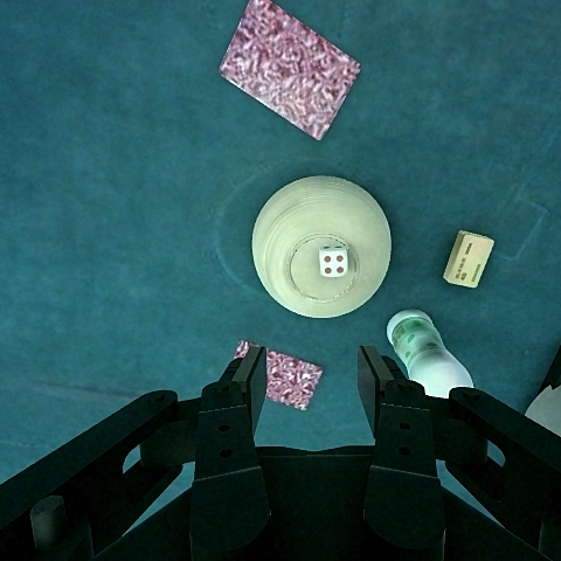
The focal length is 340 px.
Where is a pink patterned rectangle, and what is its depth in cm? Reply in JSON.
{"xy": [299, 87], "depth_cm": 23.9}
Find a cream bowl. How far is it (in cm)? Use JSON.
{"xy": [344, 216], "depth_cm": 22.5}
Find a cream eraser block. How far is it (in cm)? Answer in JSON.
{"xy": [466, 269], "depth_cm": 27.3}
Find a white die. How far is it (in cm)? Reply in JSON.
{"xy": [333, 264], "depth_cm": 21.0}
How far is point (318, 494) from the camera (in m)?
0.065
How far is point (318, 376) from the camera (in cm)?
32.6
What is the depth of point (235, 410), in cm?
8.5
